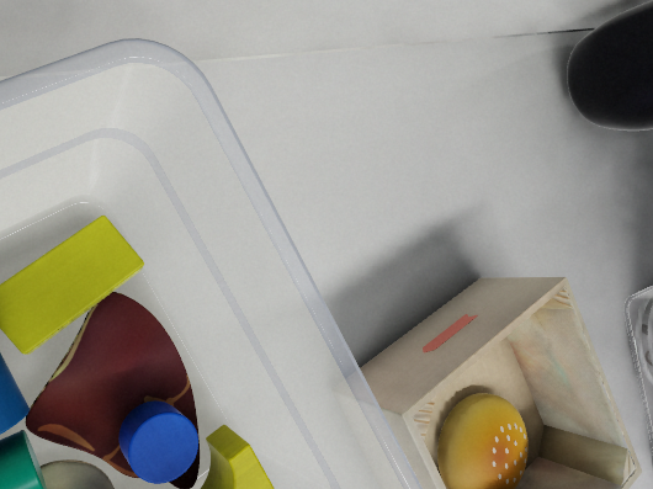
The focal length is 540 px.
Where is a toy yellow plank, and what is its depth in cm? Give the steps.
Pixel: (74, 286)
Edge pixels: (41, 256), (83, 312)
Size in pixels = √((83 − 41)² + (312 − 256)²) = 70 px
Actual size ≈ 2.9 cm
Depth = focal length × actual size ÷ size in pixels = 540 × 2.9 ÷ 70 = 22.4 cm
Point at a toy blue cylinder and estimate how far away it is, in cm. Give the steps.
Pixel: (155, 441)
Edge pixels: (129, 413), (185, 470)
Size in pixels = √((185 − 129)² + (470 − 413)²) = 80 px
Actual size ≈ 3.5 cm
Depth = focal length × actual size ÷ size in pixels = 540 × 3.5 ÷ 80 = 23.6 cm
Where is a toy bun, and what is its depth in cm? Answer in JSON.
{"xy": [473, 472], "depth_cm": 32.1}
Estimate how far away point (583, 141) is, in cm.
41.8
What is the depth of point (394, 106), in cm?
33.6
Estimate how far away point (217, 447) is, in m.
0.251
